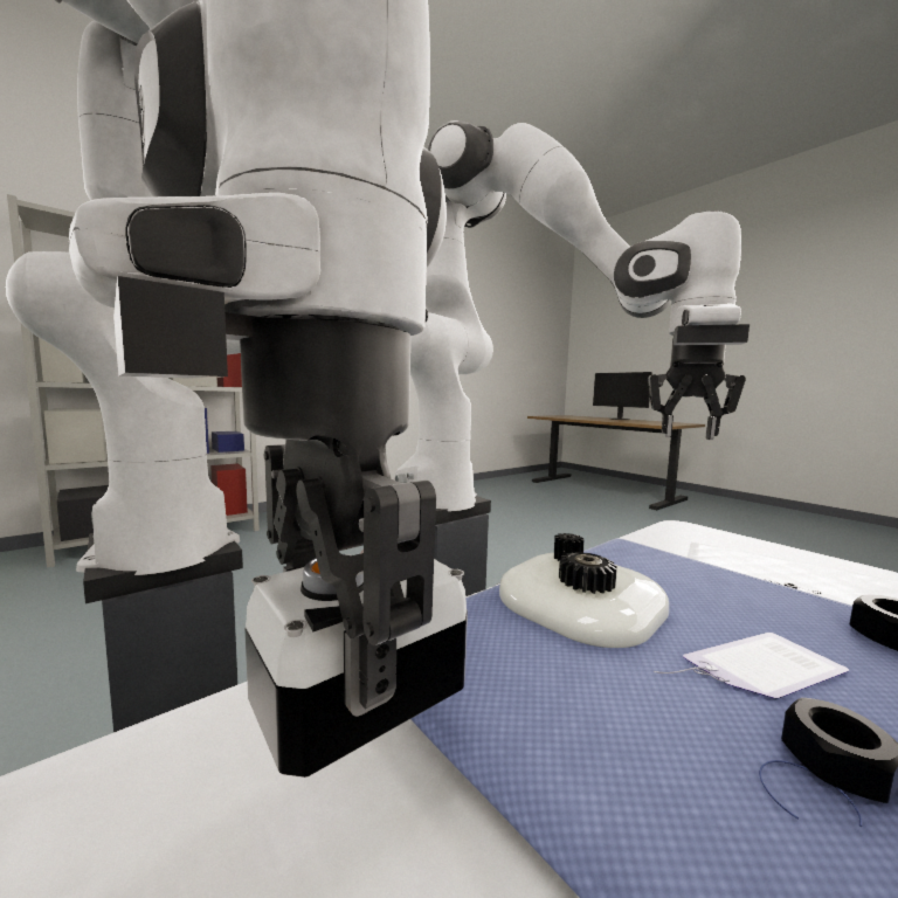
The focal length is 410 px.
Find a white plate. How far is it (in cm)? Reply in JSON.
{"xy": [586, 619], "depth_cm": 34.2}
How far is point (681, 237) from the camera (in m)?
0.634
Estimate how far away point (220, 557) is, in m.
0.571
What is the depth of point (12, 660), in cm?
141.2
